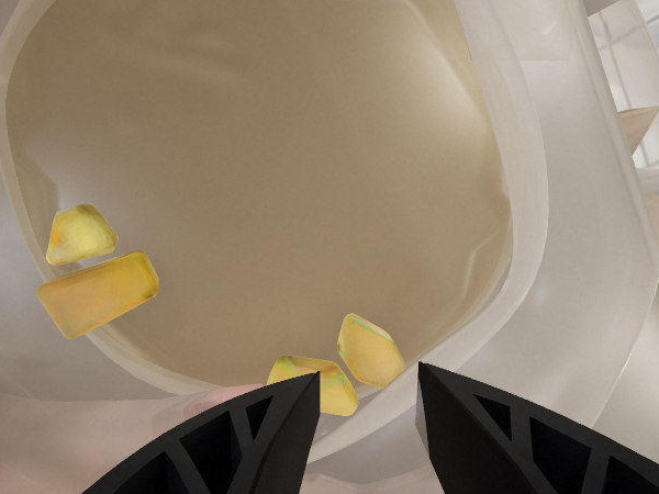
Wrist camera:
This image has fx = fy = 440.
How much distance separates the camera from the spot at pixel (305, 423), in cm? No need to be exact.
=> approx. 8cm
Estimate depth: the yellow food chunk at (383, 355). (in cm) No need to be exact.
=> approx. 13cm
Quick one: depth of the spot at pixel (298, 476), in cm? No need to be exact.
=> approx. 8cm
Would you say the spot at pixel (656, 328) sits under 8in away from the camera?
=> yes
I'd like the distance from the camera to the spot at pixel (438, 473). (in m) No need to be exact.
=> approx. 0.08m
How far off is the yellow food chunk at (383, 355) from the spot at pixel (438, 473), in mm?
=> approx. 44mm
